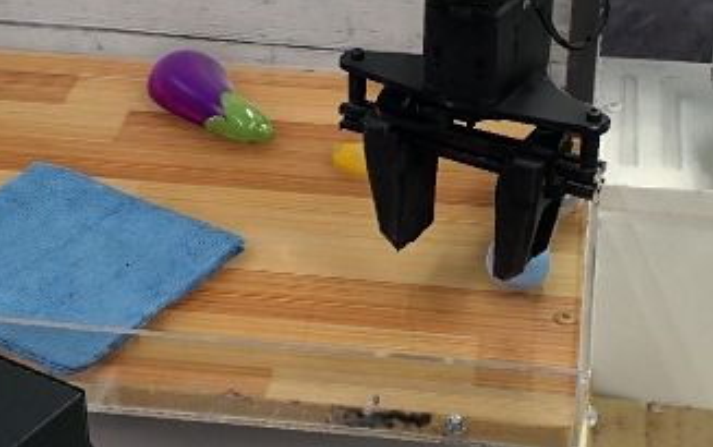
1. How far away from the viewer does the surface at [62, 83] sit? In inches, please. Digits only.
31.9
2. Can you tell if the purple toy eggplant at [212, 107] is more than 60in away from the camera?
Nope.
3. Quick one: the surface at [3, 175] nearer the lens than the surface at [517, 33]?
Nope.
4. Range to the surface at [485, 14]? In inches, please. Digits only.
22.7
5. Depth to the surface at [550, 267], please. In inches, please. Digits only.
26.8
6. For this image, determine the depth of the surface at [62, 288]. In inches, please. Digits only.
25.8
